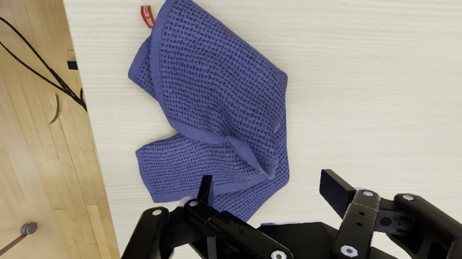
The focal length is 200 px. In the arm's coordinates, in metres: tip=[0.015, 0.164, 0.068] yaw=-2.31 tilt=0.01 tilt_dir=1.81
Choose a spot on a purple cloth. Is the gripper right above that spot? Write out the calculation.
Purple cloth: pixel (216, 127)
Going straight down, the gripper lands at: (261, 171)
Error right in the picture ≈ -0.041 m
Error up in the picture ≈ 0.037 m
Picture right, in the arm's axes = (cos(yaw), sin(yaw)) = (cos(-2.31), sin(-2.31)) = (-0.674, -0.739)
Picture up, in the arm's axes = (-sin(yaw), cos(yaw)) = (0.739, -0.674)
Move = error right × picture right + error up × picture up = -0.041 × (-0.674, -0.739) + 0.037 × (0.739, -0.674) = (0.055, 0.005) m
New position = tip + move = (0.015, 0.164) + (0.055, 0.005) = (0.070, 0.169) m
Distance to move = √(0.055² + 0.005²) = 0.055 m
Lined up (within 0.02 m)? 0.055 ≥ 0.02, so no
